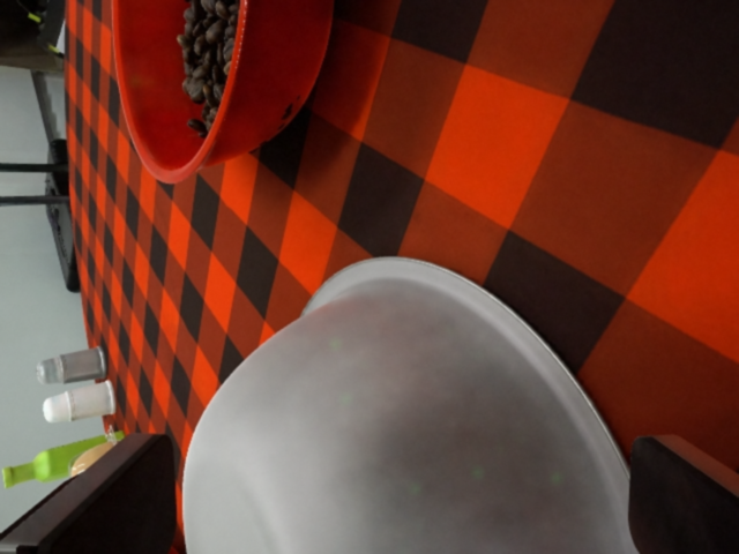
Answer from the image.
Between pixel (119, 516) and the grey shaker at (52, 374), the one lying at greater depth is the grey shaker at (52, 374).
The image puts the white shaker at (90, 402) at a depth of 0.614 meters.
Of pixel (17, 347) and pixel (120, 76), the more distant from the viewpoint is pixel (17, 347).
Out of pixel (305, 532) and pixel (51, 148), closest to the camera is pixel (305, 532).
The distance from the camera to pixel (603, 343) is 0.138 meters.
